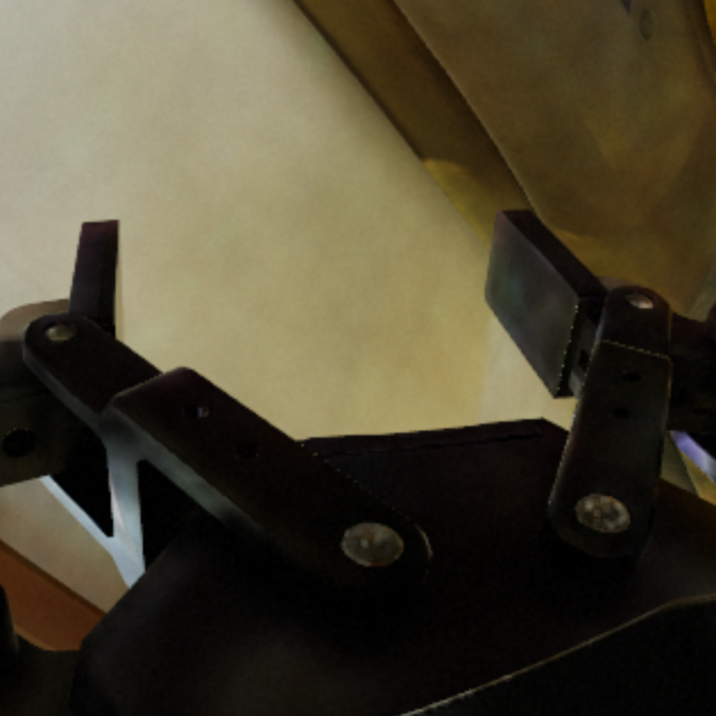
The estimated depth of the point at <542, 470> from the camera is four inches.
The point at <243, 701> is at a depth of three inches.
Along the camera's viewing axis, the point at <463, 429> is four inches out.
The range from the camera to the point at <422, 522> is four inches.
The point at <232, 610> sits three inches from the camera.
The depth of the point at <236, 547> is three inches.
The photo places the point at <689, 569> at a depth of three inches.
